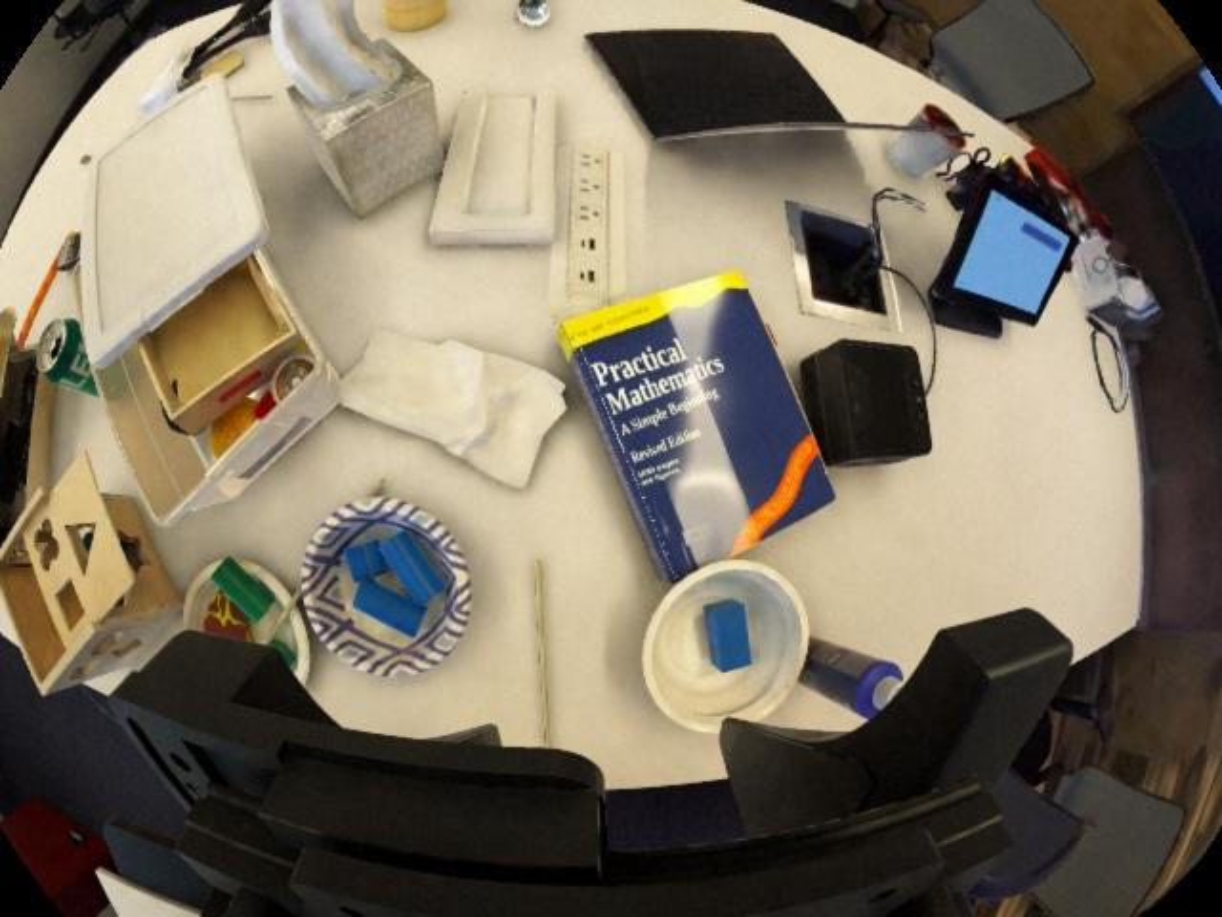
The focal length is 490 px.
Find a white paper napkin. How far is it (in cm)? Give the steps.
Location: (478, 400)
Edge pixels: (432, 439), (475, 349)
Apparent span = √((475 − 432)² + (439 − 349)²) = 100 px
Real span ≈ 8.6 cm
Distance = focal length × real span ÷ apparent span = 490 × 8.6 ÷ 100 = 42.1 cm
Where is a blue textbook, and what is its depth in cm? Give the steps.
Location: (694, 350)
Edge pixels: (648, 296), (752, 546)
Apparent span = √((752 − 648)² + (546 − 296)²) = 271 px
Real span ≈ 23.9 cm
Distance = focal length × real span ÷ apparent span = 490 × 23.9 ÷ 271 = 43.2 cm
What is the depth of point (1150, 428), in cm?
65.2
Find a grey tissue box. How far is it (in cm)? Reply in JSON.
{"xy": [390, 151], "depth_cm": 37.0}
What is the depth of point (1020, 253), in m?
0.449
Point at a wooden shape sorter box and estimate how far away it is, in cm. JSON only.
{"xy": [100, 568], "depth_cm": 22.7}
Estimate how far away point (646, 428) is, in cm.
40.8
